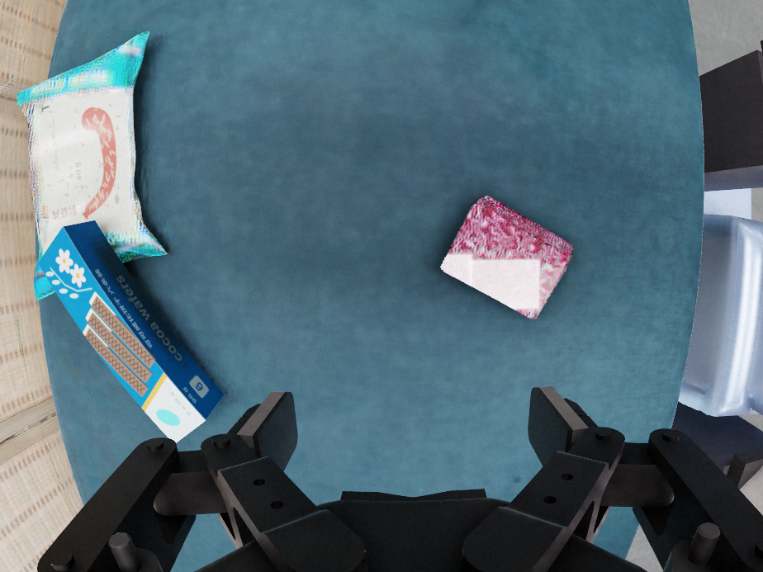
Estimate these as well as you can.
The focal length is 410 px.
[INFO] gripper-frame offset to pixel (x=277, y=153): left by 111mm, up by 132mm and forward by 190mm
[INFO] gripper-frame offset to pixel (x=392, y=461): left by 17mm, down by 143mm and forward by 193mm
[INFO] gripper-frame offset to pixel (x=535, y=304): right by 99mm, up by 8mm and forward by 175mm
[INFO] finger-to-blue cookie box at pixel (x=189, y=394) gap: 247mm
